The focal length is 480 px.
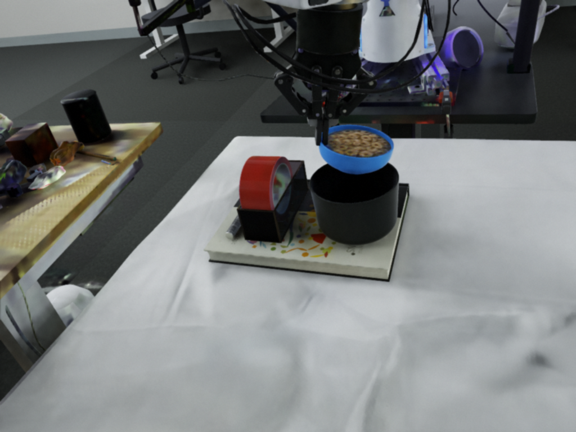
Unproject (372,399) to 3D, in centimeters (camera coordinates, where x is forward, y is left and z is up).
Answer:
(50.2, -8.8, -19.3)

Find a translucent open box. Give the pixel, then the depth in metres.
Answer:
(259, 225), 0.709 metres

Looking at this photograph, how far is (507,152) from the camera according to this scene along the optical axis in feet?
2.86

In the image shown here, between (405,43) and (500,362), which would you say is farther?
(405,43)

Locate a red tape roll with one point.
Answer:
(260, 189)

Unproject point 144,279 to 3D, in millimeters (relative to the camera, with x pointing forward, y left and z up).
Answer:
(743, 224, -98)

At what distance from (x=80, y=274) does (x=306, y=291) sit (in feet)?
5.21

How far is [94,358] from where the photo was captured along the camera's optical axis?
627mm

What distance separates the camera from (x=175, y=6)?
42.67 inches

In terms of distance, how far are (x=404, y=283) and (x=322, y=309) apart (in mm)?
119

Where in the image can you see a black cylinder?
[81,108]

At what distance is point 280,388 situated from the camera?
54.3cm

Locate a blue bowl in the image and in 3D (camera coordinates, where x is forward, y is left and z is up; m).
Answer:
(365, 145), at (0.638, -0.103, 0.094)

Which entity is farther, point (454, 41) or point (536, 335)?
point (454, 41)

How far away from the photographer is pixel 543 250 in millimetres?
656

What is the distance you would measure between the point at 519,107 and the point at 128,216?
181.8cm

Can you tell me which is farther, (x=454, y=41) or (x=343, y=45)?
(x=454, y=41)

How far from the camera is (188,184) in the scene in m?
2.45

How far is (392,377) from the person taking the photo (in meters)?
0.53

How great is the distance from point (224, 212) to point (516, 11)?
92.3 centimetres

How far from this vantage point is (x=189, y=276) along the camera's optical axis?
731 millimetres
